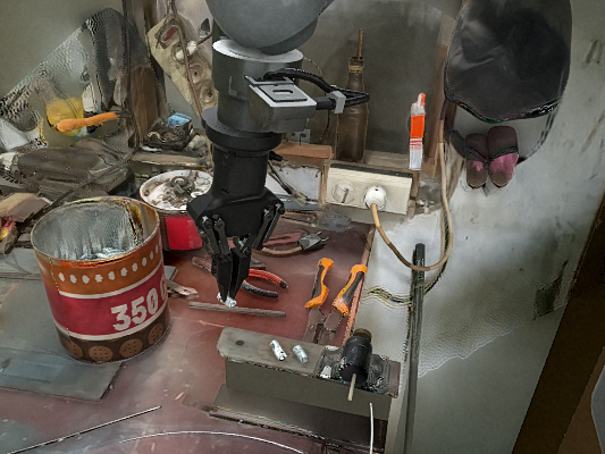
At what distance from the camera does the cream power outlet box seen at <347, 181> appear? 919 millimeters
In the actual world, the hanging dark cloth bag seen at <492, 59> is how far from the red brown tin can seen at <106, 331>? 589 millimeters
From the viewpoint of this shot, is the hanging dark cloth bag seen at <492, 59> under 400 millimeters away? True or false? false
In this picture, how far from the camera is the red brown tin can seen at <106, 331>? 675 millimeters
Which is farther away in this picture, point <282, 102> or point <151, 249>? point <151, 249>
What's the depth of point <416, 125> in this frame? 949 millimeters
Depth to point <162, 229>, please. 891 millimeters
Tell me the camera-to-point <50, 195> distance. 1027 millimeters
